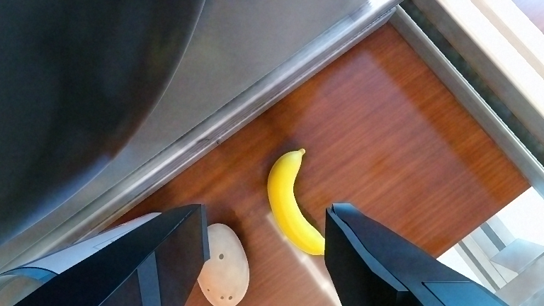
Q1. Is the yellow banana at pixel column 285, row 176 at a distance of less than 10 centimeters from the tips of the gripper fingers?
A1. yep

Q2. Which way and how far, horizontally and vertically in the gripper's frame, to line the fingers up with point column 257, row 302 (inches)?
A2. left: 0.4 inches / down: 4.5 inches

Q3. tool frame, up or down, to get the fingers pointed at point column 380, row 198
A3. down

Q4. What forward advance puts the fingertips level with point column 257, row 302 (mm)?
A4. 59 millimeters

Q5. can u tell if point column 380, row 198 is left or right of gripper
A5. right

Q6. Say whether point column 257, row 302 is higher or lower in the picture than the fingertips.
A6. lower

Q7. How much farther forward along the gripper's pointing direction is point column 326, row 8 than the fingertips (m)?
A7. 0.041 meters

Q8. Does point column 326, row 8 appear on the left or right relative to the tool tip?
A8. right

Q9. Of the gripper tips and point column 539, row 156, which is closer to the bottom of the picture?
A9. the gripper tips

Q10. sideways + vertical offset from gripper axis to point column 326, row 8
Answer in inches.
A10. right: 1.4 inches / up: 4.4 inches

